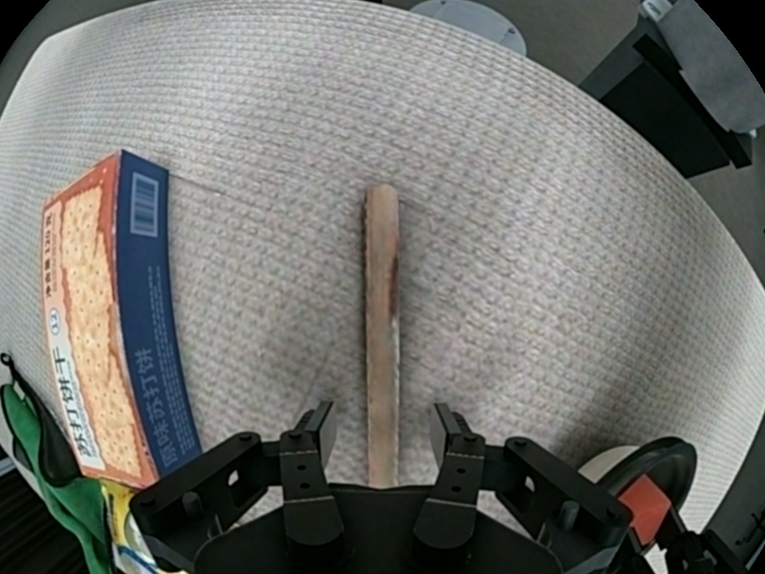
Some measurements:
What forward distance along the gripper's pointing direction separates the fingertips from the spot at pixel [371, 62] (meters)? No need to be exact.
That'd be 0.02 meters.
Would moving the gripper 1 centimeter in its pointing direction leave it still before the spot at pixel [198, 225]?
Yes.
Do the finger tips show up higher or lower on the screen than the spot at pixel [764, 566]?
In the frame, the finger tips appear higher than the spot at pixel [764, 566].
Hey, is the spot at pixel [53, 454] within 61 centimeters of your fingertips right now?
Yes.
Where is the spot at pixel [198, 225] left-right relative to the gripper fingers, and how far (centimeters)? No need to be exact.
Best guess: 11 centimeters to the left.
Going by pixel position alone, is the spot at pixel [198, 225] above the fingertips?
Yes.
